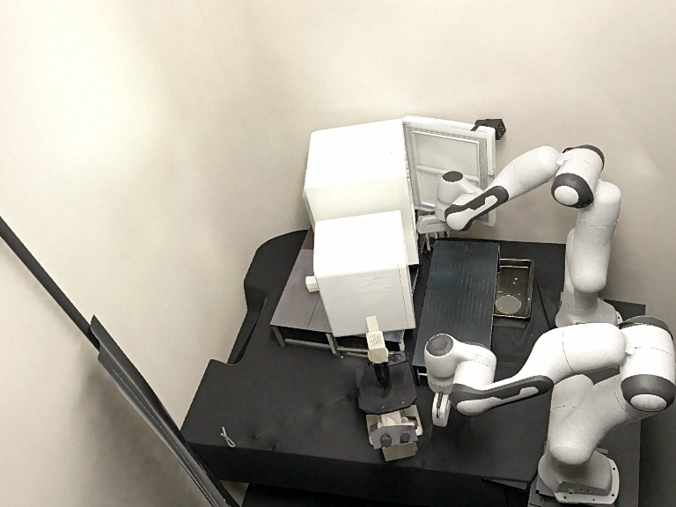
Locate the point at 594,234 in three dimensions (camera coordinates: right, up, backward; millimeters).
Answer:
(763, 56, -1735)

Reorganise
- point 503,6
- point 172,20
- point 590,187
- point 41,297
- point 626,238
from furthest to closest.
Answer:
point 626,238, point 172,20, point 503,6, point 590,187, point 41,297

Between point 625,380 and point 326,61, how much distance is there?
1.439 meters

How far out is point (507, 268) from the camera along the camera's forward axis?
2.367m

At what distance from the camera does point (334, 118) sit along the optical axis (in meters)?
2.264

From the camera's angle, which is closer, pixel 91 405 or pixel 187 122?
pixel 91 405

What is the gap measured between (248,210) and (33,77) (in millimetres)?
1217

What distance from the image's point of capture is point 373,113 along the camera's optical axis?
7.203ft

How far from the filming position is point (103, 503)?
5.733 feet

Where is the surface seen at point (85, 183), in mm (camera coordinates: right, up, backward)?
(-711, 197, -1646)

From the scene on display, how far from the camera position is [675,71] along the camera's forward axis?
1.783 m

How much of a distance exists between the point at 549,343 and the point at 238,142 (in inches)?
60.64

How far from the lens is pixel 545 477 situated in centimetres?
174.0

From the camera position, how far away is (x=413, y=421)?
190.1 centimetres

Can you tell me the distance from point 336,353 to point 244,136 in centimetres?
95.3

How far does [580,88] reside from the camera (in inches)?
74.96

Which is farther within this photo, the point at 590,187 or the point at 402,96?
the point at 402,96
